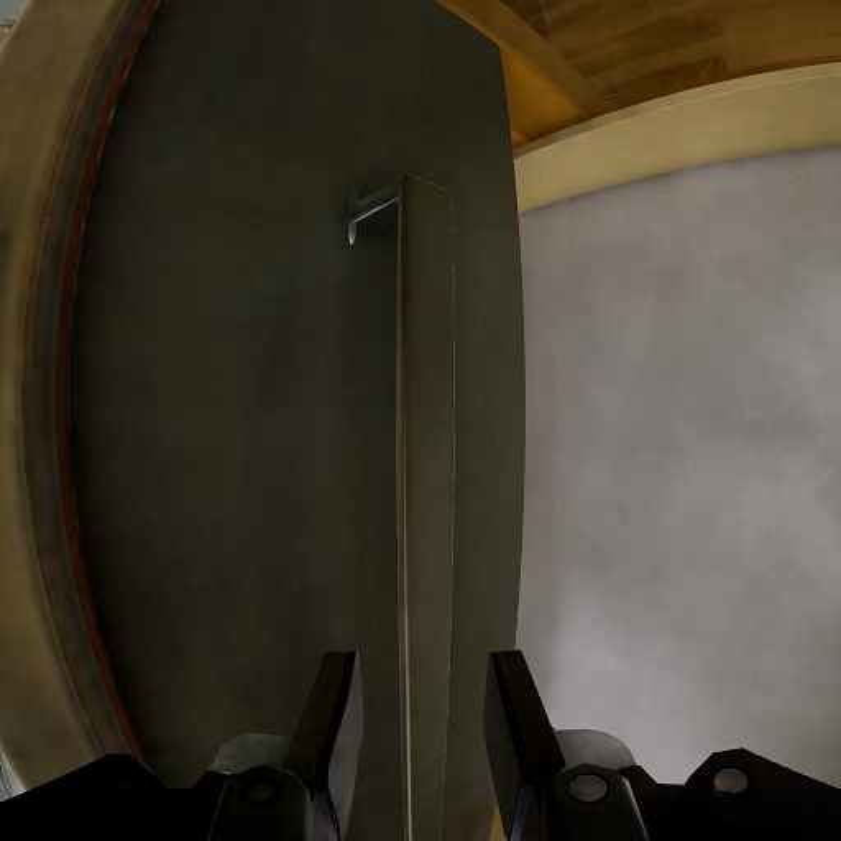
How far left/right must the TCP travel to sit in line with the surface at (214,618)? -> 0.062m left
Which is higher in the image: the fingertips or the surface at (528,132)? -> the surface at (528,132)
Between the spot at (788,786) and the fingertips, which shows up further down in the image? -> the spot at (788,786)
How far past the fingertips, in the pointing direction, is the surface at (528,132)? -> 0.231m
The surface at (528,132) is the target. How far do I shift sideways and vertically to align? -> 0.090m right, 0.292m up
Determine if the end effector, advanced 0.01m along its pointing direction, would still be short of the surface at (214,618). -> yes
